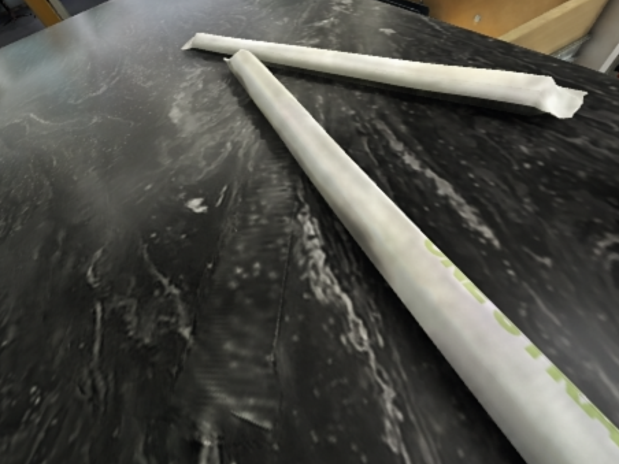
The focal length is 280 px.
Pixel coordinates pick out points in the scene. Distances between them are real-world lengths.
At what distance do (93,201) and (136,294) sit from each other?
0.067m

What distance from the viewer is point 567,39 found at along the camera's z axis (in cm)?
31.7

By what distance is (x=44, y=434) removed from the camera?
81 mm

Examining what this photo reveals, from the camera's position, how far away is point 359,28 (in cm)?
17.8

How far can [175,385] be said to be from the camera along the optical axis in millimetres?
85

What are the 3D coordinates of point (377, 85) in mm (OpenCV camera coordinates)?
(32, -77, 140)

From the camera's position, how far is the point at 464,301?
74mm

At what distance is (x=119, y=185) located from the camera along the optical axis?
0.131 metres

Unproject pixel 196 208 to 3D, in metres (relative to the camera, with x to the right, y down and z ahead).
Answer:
(-0.053, -0.012, 0.118)

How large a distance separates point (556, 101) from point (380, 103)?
0.063m

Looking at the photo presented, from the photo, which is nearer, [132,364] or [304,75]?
[132,364]

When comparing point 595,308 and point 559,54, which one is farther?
point 559,54

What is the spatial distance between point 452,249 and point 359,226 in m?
0.031

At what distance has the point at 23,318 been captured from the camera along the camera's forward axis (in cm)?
10.0

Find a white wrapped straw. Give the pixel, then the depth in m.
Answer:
(451, 318), 0.074 m

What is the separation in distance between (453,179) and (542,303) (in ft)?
0.150

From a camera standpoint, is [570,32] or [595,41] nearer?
[570,32]

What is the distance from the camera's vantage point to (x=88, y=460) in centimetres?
7.8
